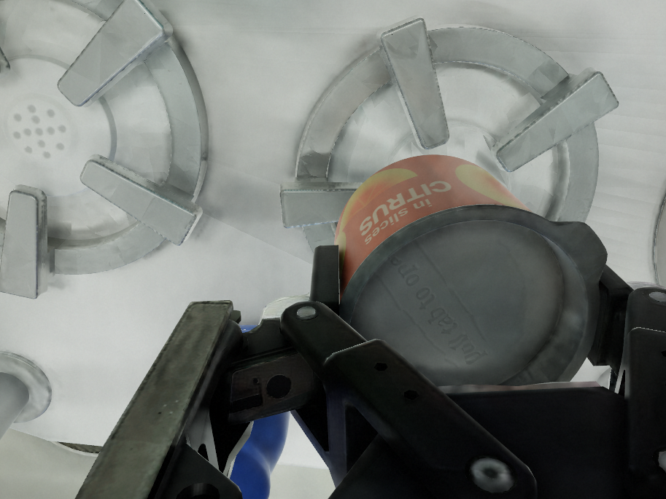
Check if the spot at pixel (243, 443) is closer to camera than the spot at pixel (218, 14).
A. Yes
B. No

A

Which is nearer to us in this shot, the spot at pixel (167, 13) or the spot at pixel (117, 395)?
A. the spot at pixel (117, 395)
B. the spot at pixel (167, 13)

B

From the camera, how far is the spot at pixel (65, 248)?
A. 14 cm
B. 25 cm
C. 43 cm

B

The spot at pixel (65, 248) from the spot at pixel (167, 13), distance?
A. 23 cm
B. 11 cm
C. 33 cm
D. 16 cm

B

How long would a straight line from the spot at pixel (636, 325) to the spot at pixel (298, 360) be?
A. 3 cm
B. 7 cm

B

